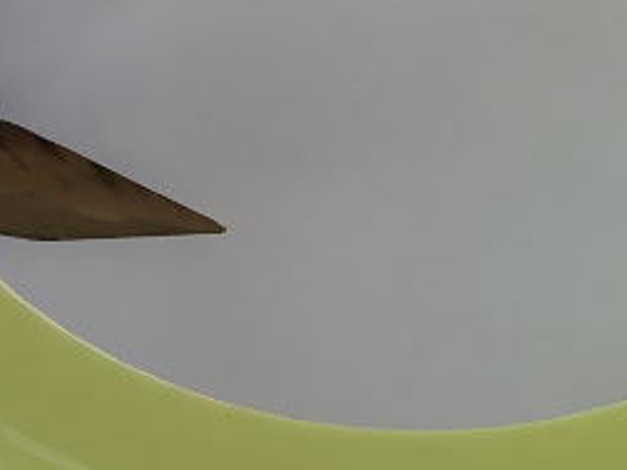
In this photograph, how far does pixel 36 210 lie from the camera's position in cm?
29.2

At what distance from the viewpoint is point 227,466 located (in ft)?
0.237

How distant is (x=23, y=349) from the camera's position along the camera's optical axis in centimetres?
7.6

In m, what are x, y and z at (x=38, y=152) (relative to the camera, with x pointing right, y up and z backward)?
(-0.046, 0.014, -0.293)

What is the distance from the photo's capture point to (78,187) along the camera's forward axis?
292 millimetres

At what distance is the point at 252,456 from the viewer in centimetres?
7.2

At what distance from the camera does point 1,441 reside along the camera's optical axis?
0.075 meters

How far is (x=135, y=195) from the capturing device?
29.4cm

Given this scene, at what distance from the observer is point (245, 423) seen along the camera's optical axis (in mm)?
74

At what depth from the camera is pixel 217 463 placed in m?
0.072

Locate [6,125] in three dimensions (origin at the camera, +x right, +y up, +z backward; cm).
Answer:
(-5.1, 1.8, -29.4)

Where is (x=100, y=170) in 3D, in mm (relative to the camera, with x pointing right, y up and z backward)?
(-36, 11, -294)
